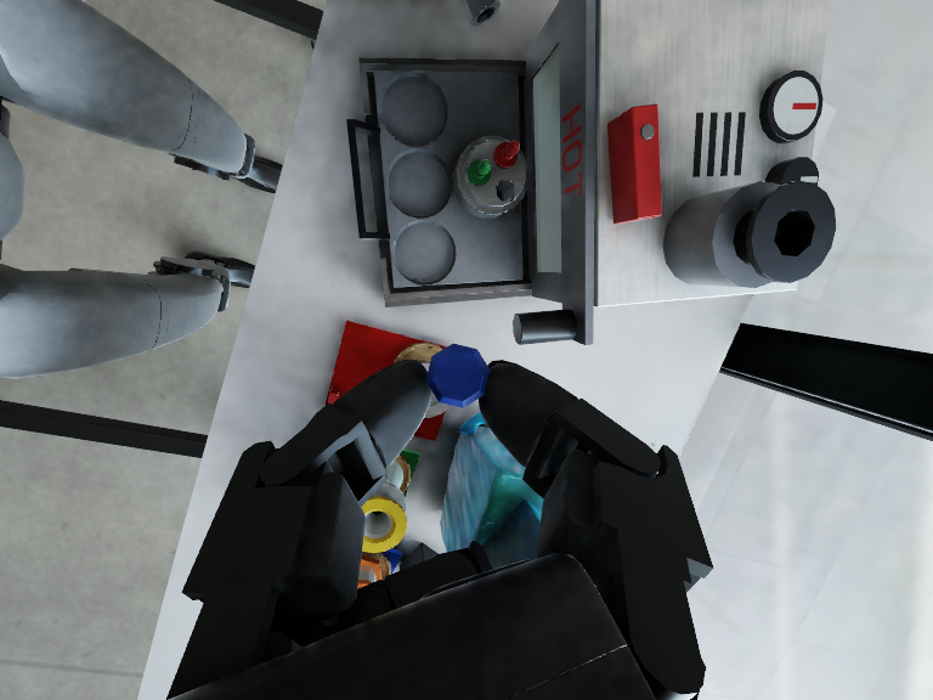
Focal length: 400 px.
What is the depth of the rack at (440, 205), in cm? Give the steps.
True size ≈ 10.7 cm
Edges: (353, 181), (528, 170)
Size in the image = √((528 − 353)² + (181 − 170)²) = 175 px
Distance from the camera = focal length × true size ÷ size in the image = 400 × 10.7 ÷ 175 = 24.5 cm
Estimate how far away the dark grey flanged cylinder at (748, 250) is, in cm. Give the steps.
True size ≈ 4.6 cm
Edges: (747, 183), (750, 288)
Size in the image = √((750 − 747)² + (288 − 183)²) = 105 px
Distance from the camera = focal length × true size ÷ size in the image = 400 × 4.6 ÷ 105 = 17.5 cm
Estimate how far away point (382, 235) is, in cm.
25.8
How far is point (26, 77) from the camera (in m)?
0.29
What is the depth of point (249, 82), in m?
0.88
